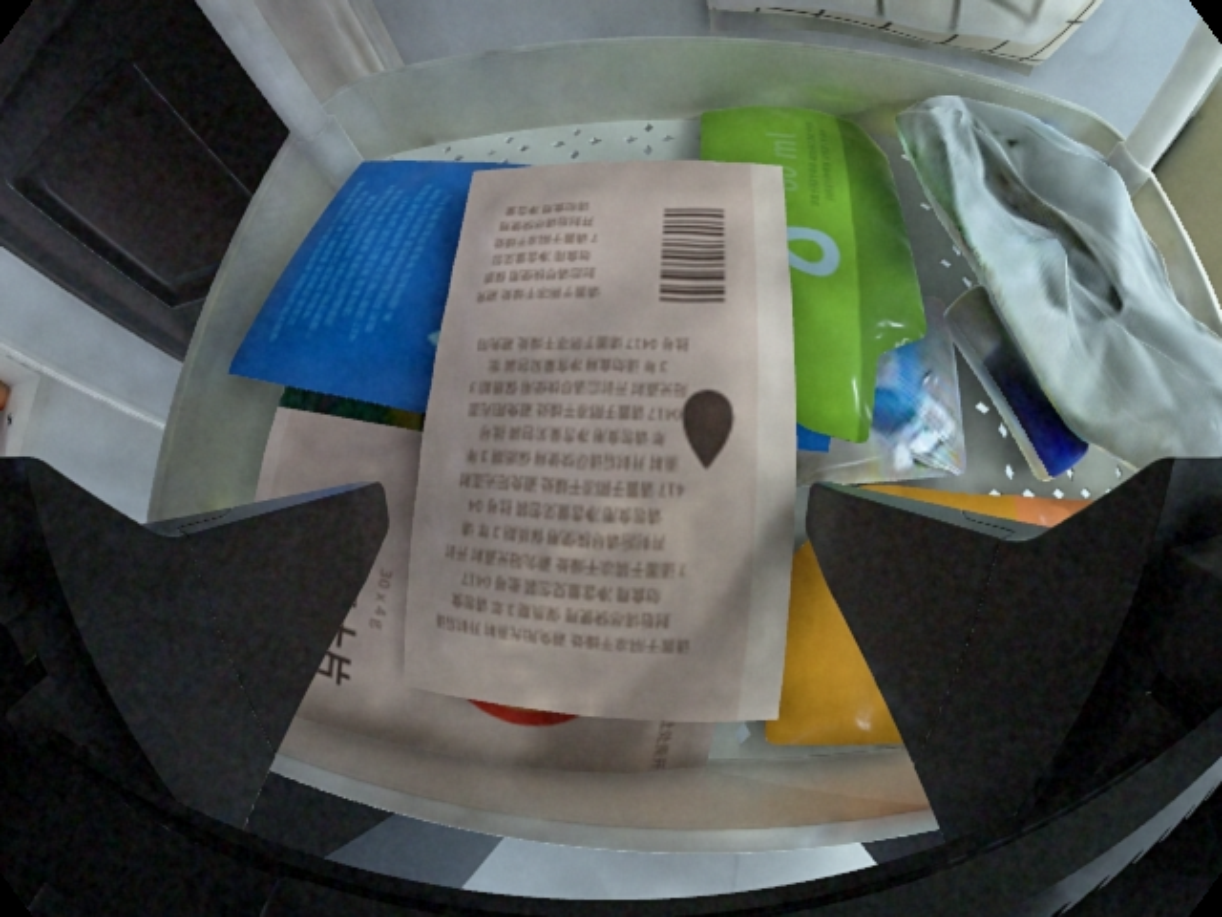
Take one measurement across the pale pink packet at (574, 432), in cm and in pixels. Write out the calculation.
True size: about 8.4 cm
Opposite edges: (423, 422), (795, 448)
Apparent size = sqrt((795 - 423)^2 + (448 - 422)^2) = 373 px
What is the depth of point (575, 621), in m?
0.097
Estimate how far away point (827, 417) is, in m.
0.109
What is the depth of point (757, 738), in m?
0.110
